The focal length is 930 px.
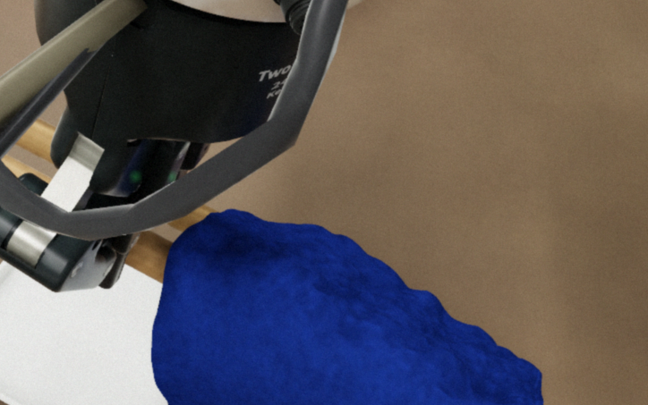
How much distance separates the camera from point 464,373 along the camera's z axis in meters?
0.32

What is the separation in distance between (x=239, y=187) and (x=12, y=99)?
14.29 inches

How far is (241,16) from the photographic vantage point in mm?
193

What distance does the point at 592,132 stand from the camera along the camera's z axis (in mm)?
613

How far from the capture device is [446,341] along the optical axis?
13.40 inches

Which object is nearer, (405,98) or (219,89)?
(219,89)

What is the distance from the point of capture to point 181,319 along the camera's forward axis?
332mm

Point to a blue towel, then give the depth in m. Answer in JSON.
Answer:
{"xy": [254, 299], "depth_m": 0.322}

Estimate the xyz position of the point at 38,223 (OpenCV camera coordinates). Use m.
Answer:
(-0.045, 0.003, 0.149)

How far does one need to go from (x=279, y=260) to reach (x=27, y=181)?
0.10m

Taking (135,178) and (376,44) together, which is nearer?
(135,178)

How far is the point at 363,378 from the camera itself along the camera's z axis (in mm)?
314

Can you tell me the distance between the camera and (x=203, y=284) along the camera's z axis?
32.6 cm

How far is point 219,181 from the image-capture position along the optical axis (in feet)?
0.39

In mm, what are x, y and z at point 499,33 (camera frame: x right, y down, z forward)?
(124, -119, 658)

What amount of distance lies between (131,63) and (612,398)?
0.36 m

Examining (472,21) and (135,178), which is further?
(472,21)

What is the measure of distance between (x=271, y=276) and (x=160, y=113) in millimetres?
107
